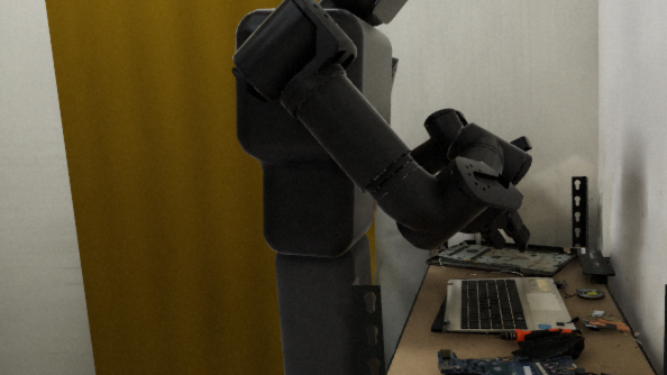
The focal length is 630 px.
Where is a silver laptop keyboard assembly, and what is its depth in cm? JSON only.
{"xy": [539, 302], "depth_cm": 107.6}
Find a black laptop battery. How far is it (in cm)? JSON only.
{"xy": [595, 270], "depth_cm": 121.5}
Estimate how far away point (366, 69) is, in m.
0.950
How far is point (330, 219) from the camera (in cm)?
98.5
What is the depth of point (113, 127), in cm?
169.3
